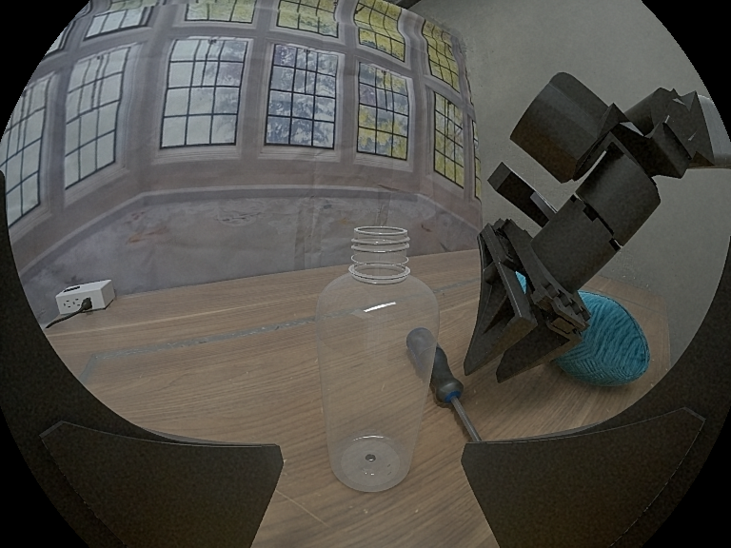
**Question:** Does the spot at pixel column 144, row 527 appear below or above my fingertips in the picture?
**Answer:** Below

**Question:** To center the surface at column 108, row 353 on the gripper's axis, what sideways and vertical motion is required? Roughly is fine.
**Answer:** Left: 37 centimetres / down: 6 centimetres

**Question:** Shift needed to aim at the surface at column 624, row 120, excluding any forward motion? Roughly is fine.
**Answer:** Right: 17 centimetres / up: 17 centimetres

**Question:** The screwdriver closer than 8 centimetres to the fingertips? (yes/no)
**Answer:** No

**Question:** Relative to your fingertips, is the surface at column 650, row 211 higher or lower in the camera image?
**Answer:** Higher

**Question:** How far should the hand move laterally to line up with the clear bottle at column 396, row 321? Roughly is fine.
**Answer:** Right: 1 centimetre

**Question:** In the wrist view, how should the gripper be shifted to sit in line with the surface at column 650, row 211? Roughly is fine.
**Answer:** Right: 19 centimetres / up: 11 centimetres

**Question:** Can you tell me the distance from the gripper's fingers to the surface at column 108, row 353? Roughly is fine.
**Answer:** 40 centimetres

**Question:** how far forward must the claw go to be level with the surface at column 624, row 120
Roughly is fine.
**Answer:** 3 centimetres

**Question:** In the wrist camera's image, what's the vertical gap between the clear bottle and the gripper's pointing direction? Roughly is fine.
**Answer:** Up: 5 centimetres

